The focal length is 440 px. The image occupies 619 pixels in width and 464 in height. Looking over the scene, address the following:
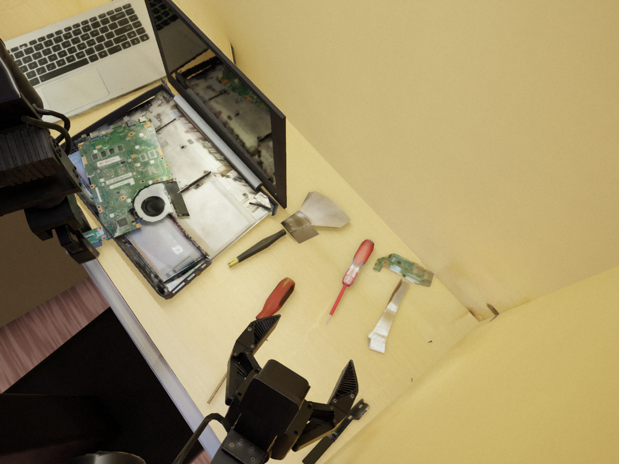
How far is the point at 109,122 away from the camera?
832mm

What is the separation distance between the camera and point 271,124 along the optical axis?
595 mm

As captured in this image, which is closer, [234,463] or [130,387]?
[234,463]

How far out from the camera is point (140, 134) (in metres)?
0.807

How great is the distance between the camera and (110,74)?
0.857 meters

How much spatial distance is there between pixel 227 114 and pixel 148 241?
0.249 meters

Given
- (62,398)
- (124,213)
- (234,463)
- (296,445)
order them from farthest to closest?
(62,398) > (124,213) > (296,445) > (234,463)

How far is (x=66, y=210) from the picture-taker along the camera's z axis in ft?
1.887

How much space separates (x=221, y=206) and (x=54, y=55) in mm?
470

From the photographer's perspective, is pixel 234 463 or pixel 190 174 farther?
pixel 190 174

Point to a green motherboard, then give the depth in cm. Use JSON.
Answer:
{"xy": [113, 156], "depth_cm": 78.7}

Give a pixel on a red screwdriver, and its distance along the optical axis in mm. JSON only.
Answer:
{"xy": [359, 257], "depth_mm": 733}

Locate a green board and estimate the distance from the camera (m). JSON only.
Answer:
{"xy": [398, 262], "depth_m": 0.750}

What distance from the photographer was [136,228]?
0.739 meters

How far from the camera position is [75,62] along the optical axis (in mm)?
863

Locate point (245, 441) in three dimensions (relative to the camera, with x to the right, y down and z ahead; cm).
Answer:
(-5.7, 18.7, 39.4)

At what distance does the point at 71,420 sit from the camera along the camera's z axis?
1125mm

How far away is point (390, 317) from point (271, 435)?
14.77 inches

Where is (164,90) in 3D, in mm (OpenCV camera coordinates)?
(-281, -275, 853)

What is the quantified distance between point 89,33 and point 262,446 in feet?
2.859
